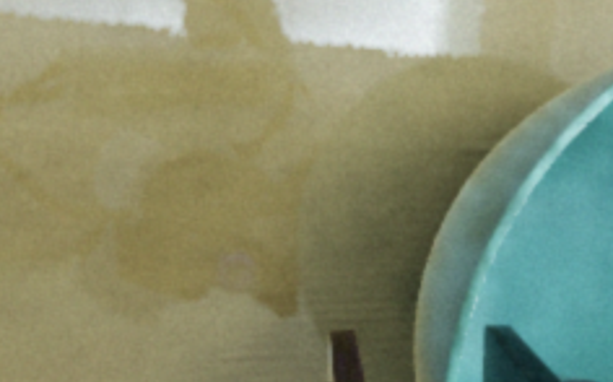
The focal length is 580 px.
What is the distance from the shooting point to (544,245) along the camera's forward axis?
204 millimetres

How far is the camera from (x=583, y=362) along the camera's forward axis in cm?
21.6

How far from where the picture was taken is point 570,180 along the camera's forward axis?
201 millimetres

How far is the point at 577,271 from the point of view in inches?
8.23

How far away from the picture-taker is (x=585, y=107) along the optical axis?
0.124 metres

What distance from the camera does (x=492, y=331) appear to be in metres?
0.156

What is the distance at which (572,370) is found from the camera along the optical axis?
21.6cm
